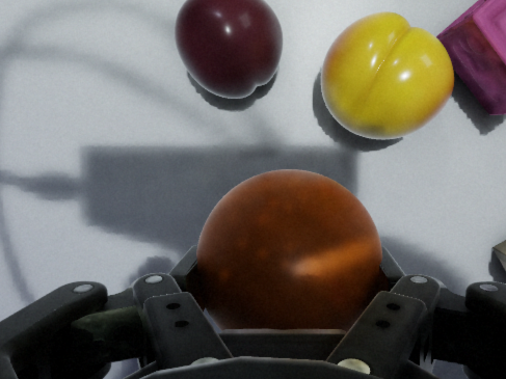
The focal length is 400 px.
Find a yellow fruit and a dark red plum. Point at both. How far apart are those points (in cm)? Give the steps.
Yellow fruit: pixel (400, 62), depth ≈ 16.5 cm
Dark red plum: pixel (220, 16), depth ≈ 17.2 cm
Gap across the image ≈ 7.9 cm
Depth gap = 17.2 - 16.5 = 0.7 cm
Straight-line distance = sqrt(gap across the image^2 + depth gap^2) = sqrt(7.9^2 + 0.7^2) = 7.9 cm
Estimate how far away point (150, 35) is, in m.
0.221
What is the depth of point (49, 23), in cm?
22.0
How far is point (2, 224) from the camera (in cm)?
23.6
